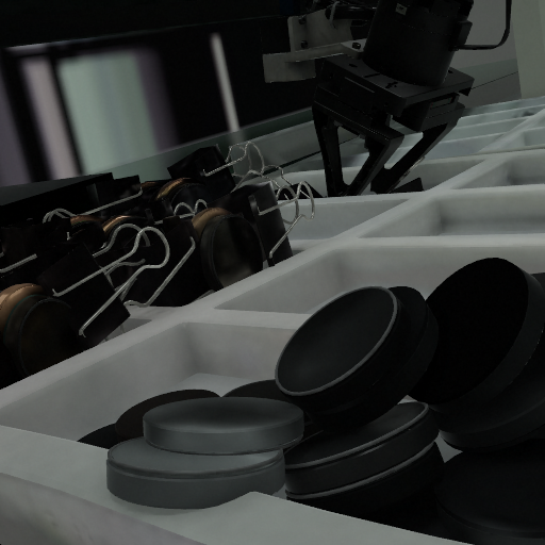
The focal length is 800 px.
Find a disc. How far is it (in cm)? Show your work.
Pixel: (149, 477)
Edge pixels: (106, 468), (284, 483)
Size in the image = √((284 - 106)² + (483 - 468)²) = 179 px
Physical size ≈ 3.9 cm
Depth = focal length × physical size / size in the image = 800 × 3.9 / 179 = 17.4 cm
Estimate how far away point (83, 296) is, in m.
0.307
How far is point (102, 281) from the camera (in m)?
0.313
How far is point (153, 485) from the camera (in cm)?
16.5
